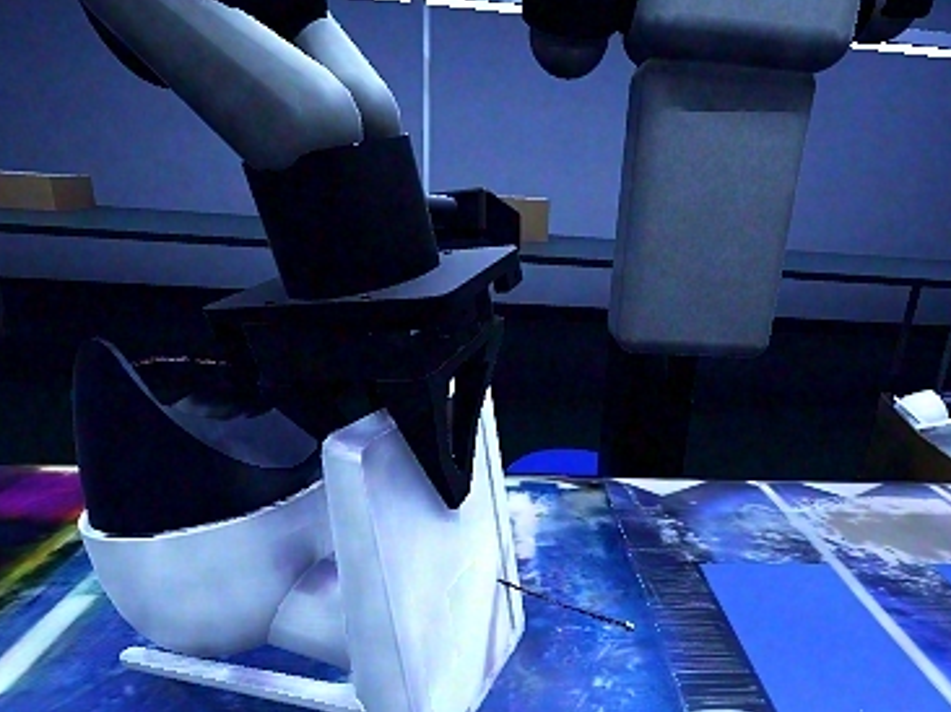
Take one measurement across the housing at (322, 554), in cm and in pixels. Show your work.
True size ~ 19.8 cm
Opposite edges: (86, 502), (522, 598)
Size in the image = sqrt((522 - 86)**2 + (598 - 502)**2) = 446 px
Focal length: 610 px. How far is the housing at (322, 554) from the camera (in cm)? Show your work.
Distance from the camera = focal length * true size / size in the image = 610 * 19.8 / 446 = 27.1 cm
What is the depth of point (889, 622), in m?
0.44
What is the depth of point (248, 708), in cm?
33.4
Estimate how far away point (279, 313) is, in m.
0.21
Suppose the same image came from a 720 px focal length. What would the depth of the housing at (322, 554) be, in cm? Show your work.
Distance from the camera = focal length * true size / size in the image = 720 * 19.8 / 446 = 32.0 cm
